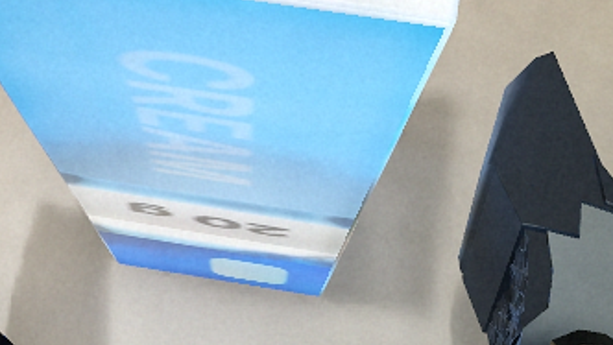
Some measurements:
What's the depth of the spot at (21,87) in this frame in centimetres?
8.8
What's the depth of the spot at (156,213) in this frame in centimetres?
12.9
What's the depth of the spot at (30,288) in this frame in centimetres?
17.1
